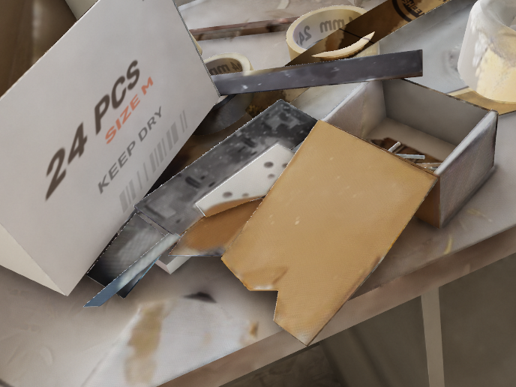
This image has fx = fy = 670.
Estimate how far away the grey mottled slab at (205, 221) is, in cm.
61.8
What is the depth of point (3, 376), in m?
0.565
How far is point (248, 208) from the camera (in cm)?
58.7
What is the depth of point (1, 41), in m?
0.671
